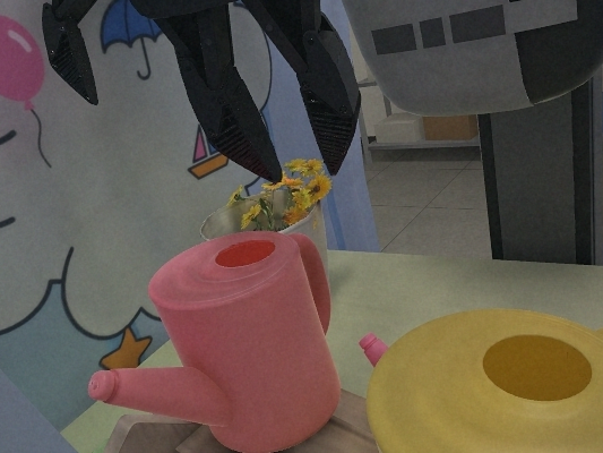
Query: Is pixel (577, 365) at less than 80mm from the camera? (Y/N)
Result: N
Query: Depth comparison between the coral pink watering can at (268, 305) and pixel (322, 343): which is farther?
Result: Pixel (322, 343)
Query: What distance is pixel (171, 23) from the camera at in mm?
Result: 264mm
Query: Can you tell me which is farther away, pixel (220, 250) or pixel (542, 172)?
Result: Pixel (542, 172)
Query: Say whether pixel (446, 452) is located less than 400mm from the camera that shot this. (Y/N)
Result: Y
